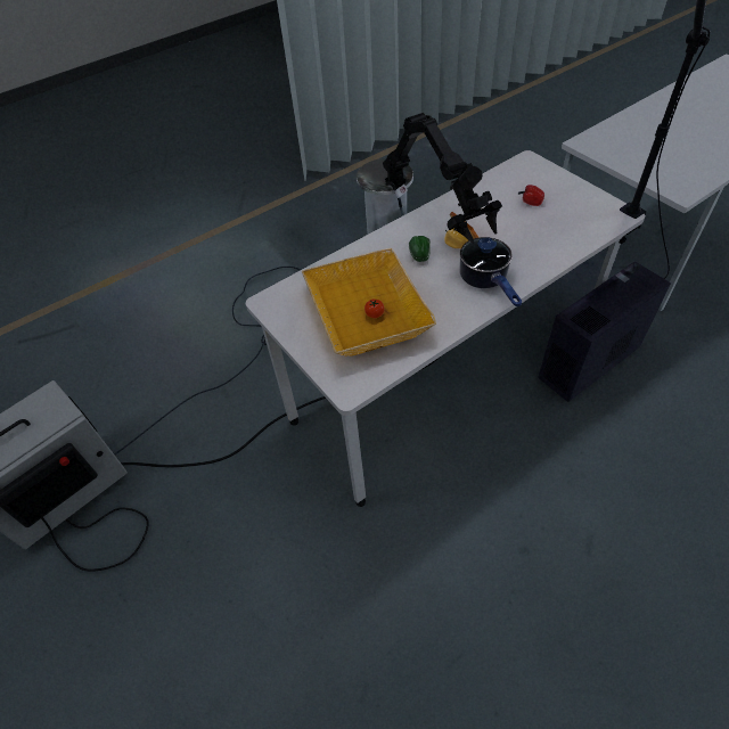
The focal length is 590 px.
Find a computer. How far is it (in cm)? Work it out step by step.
Position in the image: (594, 342)
Endpoints: (537, 377), (665, 279)
Size in pixels = sqrt((665 - 537)**2 + (377 - 279)**2) = 161 px
Real size ~ 65.1 cm
Depth = focal length * real size / size in pixels = 590 * 65.1 / 161 = 238.6 cm
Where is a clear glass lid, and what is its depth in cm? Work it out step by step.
Position in the image: (481, 256)
Endpoints: (460, 254), (512, 254)
Size in pixels = 512 - 460 = 52 px
Real size ~ 17.2 cm
Depth = focal length * real size / size in pixels = 590 * 17.2 / 52 = 195.2 cm
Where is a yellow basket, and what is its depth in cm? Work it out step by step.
Position in the image: (409, 322)
Endpoints: (320, 315), (415, 287)
Size in pixels = sqrt((415 - 320)**2 + (315 - 287)**2) = 99 px
Real size ~ 32.5 cm
Depth = focal length * real size / size in pixels = 590 * 32.5 / 99 = 193.7 cm
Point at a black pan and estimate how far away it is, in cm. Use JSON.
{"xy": [473, 280], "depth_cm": 196.6}
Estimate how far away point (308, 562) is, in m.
2.20
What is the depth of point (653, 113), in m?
2.61
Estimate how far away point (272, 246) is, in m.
3.34
